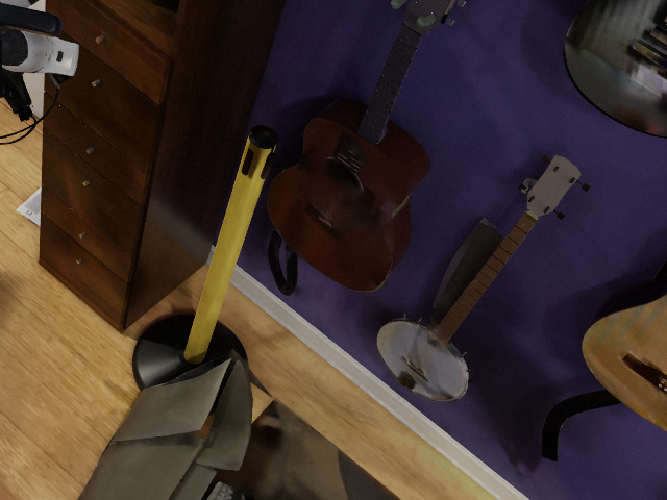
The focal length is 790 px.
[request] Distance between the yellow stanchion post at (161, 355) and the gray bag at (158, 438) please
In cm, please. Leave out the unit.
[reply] 29
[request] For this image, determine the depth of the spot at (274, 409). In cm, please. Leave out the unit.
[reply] 245
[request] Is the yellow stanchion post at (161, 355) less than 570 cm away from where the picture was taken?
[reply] Yes.
